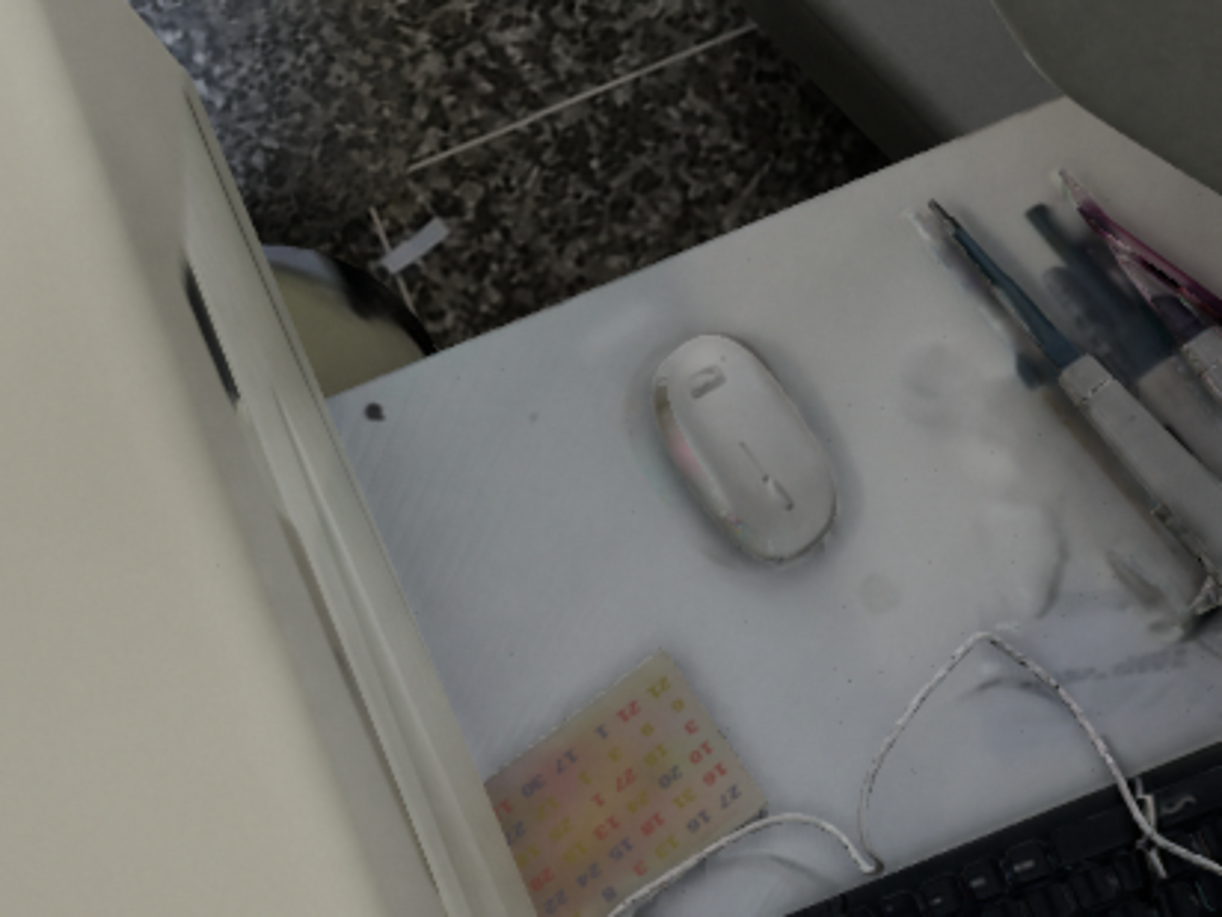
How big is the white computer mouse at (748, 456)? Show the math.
Real size ≈ 10.4 cm
Edge pixels: (677, 350), (809, 548)
Size in the image = √((809 - 677)² + (548 - 350)²) = 238 px
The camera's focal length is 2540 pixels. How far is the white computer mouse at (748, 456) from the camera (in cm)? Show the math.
Depth = focal length · real size / size in the image = 2540 · 10.4 / 238 = 111.0 cm
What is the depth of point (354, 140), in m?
2.12
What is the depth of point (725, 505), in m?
1.10
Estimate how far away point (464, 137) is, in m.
2.11
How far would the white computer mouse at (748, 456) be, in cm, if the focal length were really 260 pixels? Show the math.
Depth = focal length · real size / size in the image = 260 · 10.4 / 238 = 11.4 cm
